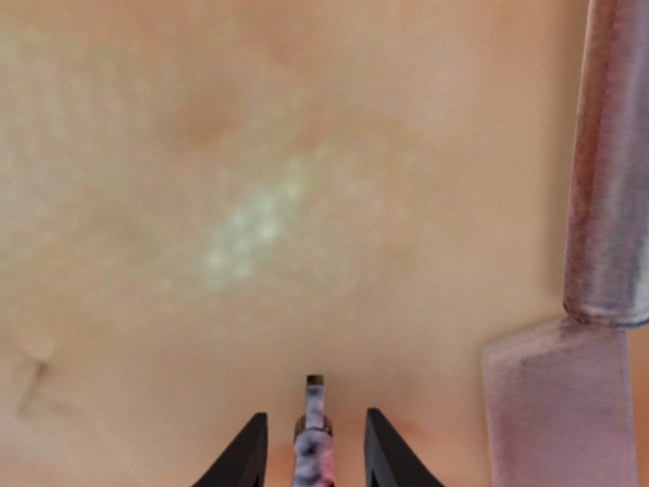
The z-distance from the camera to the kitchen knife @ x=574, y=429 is 10.8 cm.
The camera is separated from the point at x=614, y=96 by 7.0 cm.
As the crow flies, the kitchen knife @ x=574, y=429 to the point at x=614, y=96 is 9.0 cm.
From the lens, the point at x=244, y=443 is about 8.6 cm away.
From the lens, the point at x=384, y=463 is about 7.9 cm away.
